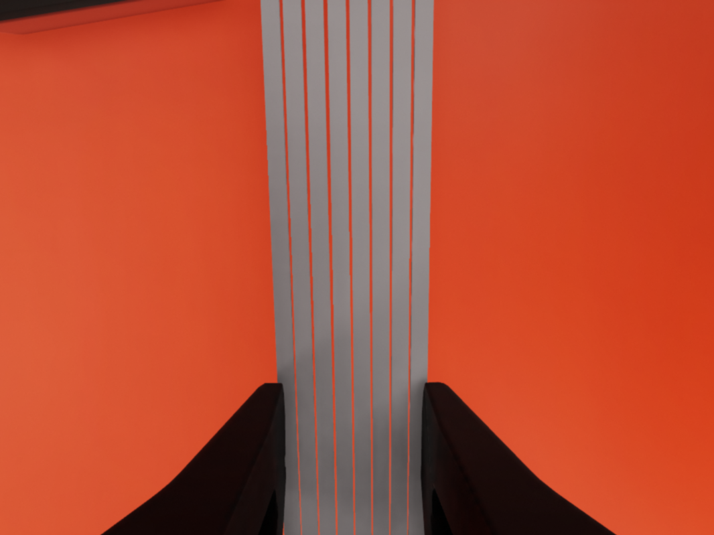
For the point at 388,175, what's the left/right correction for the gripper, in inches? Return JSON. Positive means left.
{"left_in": -0.2}
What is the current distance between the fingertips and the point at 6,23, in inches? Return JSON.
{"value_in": 3.8}
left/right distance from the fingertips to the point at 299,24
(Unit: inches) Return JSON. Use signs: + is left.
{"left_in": 0.3}
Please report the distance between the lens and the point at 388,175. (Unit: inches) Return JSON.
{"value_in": 4.0}
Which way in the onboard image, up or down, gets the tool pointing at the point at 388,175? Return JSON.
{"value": "up"}
